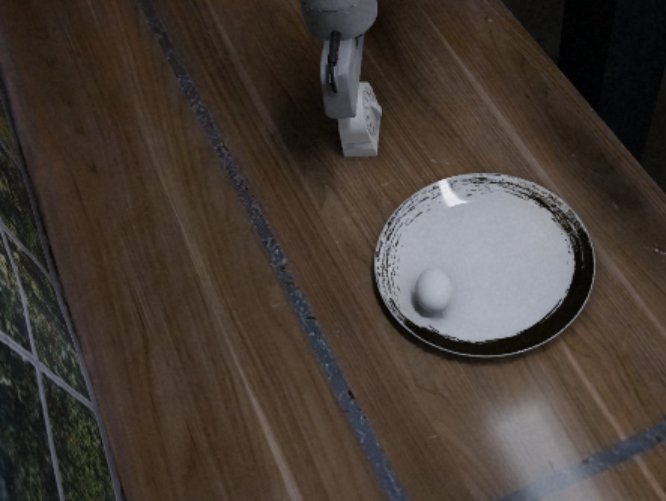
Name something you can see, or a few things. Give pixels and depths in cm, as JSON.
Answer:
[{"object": "white egg", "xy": [438, 298], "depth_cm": 101.2}, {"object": "plate", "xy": [526, 248], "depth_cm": 107.7}]

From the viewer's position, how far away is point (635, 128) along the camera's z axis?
5.886ft

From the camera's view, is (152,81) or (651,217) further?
(152,81)

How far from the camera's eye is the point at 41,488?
0.798 m

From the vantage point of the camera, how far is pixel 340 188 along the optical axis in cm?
116.8

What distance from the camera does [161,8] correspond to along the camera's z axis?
141.5cm

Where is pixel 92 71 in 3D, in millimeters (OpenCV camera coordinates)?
(-372, -277, 1356)

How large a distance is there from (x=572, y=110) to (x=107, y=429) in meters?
0.725

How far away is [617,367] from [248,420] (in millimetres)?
417

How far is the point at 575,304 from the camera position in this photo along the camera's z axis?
1016 mm

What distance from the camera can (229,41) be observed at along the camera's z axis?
135.1cm

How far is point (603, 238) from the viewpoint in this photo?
3.526 ft

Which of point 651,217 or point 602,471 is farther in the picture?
point 651,217

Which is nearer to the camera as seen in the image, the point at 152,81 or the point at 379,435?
the point at 379,435

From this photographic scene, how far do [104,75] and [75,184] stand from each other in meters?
0.208

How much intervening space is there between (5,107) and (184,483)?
68.6 centimetres

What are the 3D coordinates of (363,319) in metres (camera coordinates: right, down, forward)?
(0.036, 0.083, 1.057)

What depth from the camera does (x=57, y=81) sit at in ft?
4.439
